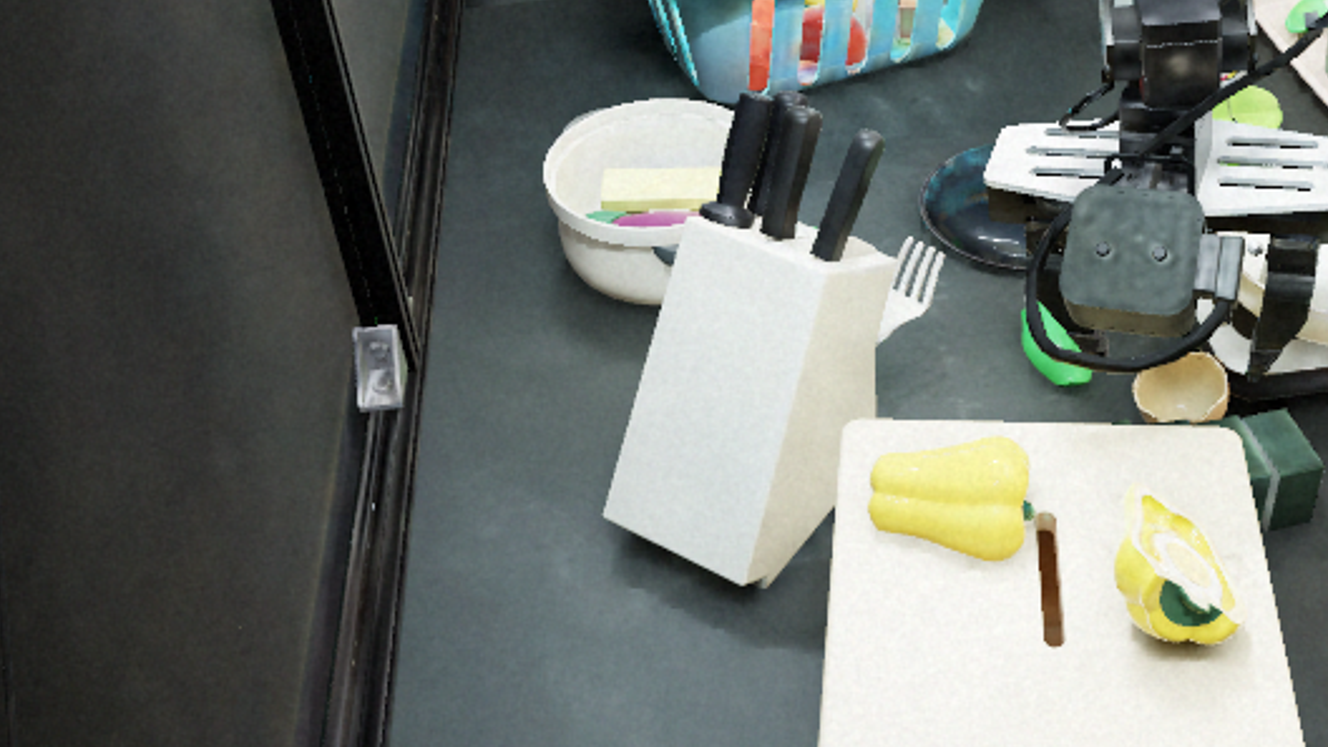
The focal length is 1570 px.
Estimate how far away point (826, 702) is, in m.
0.496
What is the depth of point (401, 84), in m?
0.956
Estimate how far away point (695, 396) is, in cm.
65.1
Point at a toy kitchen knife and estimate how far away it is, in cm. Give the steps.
Location: (798, 129)
Edges: (776, 241), (805, 108)
Span in pixels = sqrt((805 - 776)**2 + (241 - 108)**2) = 136 px
Real span ~ 5.6 cm
Distance from the camera = focal length * real span / span in pixels = 1570 * 5.6 / 136 = 64.6 cm
